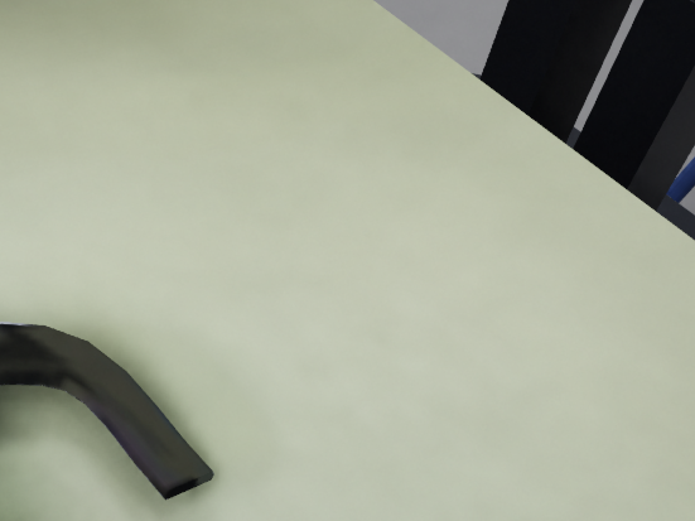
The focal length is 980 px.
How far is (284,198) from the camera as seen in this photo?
0.178m

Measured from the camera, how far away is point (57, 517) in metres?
0.124

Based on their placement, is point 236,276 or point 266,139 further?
point 266,139

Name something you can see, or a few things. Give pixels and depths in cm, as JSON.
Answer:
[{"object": "black strip", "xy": [141, 442], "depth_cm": 13.0}]

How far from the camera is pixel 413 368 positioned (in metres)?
0.156

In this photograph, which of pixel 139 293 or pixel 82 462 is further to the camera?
pixel 139 293

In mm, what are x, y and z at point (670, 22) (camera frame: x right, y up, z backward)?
(202, 149, -635)

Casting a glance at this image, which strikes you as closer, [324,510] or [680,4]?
[324,510]

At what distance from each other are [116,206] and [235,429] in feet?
0.162

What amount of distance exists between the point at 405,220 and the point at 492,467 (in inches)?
2.09

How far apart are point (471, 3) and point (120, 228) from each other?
1717 millimetres

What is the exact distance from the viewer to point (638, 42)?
0.656 metres

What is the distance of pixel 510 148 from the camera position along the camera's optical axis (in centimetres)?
20.4

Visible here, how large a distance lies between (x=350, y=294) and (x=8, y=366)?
0.059 meters

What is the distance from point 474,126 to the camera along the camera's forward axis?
20.7 cm

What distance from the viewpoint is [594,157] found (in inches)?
28.07

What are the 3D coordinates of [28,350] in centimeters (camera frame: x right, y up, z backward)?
(-4.4, -1.2, -13.2)

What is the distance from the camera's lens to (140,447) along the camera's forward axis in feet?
0.425
